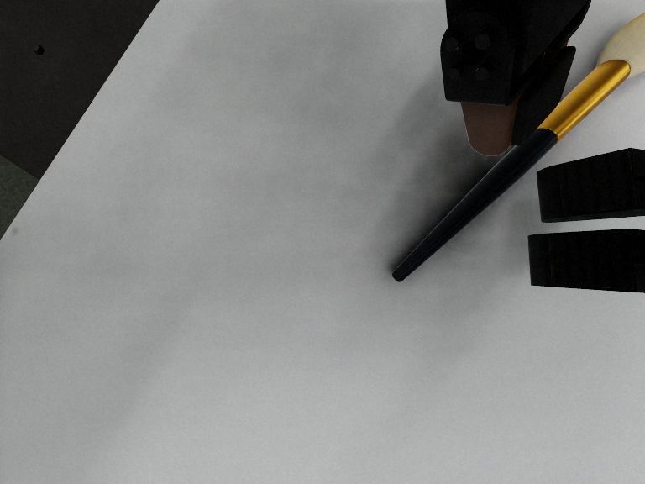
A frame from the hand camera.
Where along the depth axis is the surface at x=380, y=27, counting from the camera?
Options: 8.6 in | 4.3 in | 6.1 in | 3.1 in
4.3 in
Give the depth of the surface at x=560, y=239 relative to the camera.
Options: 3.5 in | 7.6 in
3.5 in
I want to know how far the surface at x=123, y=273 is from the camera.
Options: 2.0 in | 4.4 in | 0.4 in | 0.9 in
4.4 in
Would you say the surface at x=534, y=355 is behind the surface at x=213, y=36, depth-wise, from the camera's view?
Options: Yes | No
Yes
